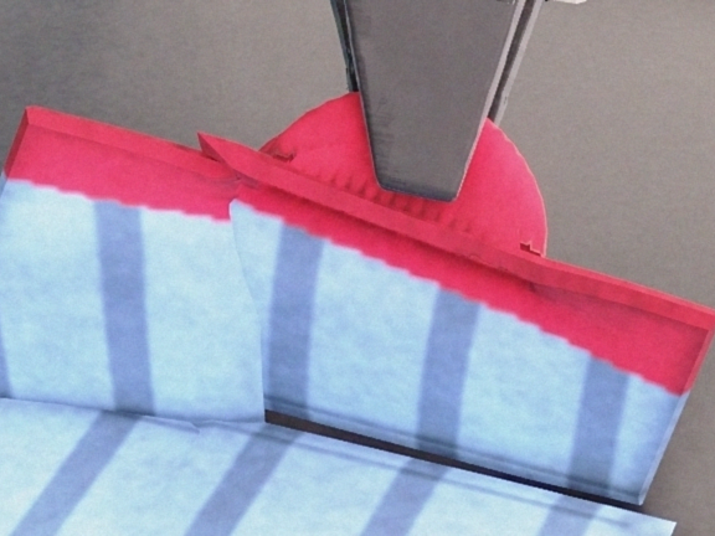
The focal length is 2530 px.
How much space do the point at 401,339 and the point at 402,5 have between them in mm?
57

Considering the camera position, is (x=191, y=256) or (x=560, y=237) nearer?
(x=191, y=256)

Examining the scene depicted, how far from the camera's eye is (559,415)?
408 mm

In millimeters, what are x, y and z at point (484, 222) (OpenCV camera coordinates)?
(19, -7, 386)

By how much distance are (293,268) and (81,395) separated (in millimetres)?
49

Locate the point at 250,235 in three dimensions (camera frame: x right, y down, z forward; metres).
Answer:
(-0.017, -0.005, 0.403)

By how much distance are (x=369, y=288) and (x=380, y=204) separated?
0.82 inches

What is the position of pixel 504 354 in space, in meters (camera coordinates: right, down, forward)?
(0.023, 0.014, 0.403)

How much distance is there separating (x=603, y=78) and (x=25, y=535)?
0.641 feet

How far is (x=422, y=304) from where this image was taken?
402 mm

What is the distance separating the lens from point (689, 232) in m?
0.491

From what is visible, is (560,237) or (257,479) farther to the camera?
(560,237)

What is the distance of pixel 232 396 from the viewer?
16.67 inches

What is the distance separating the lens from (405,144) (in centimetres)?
38.2

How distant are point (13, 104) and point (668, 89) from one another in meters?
0.139

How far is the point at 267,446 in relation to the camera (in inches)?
16.56

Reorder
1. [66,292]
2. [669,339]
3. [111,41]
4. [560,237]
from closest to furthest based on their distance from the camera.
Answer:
[669,339], [66,292], [560,237], [111,41]

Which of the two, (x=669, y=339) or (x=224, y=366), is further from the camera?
(x=224, y=366)

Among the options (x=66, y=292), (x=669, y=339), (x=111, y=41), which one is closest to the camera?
(x=669, y=339)

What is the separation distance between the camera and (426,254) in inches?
15.64

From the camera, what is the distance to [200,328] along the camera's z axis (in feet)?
1.358

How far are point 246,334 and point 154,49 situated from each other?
152 mm

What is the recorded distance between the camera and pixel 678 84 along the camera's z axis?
542mm
